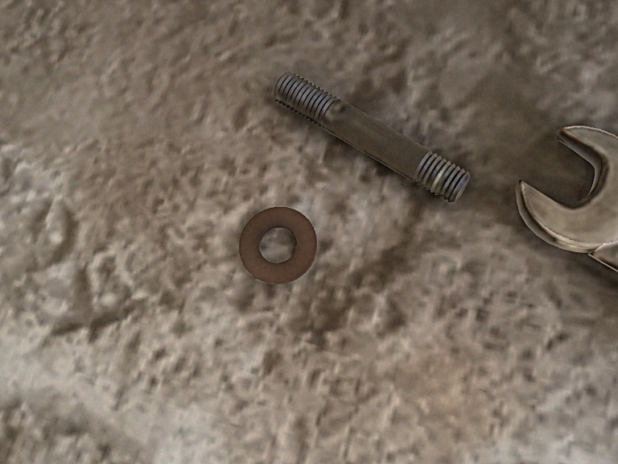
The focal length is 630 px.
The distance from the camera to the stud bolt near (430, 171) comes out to 17.5 cm.
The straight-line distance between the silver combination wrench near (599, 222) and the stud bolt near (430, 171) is 4.6 cm.
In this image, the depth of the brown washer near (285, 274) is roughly 18.0 cm.
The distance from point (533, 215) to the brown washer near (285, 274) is 7.0 cm.
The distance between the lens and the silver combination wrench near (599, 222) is 16.7 cm.
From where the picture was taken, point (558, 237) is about 16.7 cm away.
